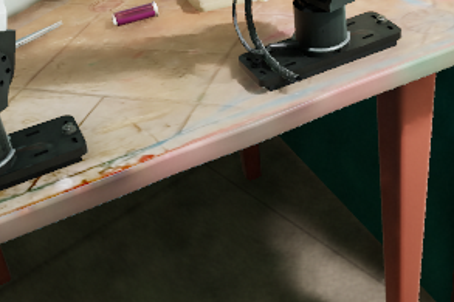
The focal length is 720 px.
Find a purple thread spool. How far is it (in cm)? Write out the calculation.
Position in the image: (152, 10)
Opposite edges: (113, 20), (157, 8)
Size in the image = √((157 − 113)² + (20 − 8)²) = 46 px
Real size ≈ 6.2 cm
Depth = focal length × real size / size in the image = 720 × 6.2 / 46 = 97.0 cm
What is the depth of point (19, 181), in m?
0.71
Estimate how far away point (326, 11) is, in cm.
82.0
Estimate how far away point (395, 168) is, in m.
1.04
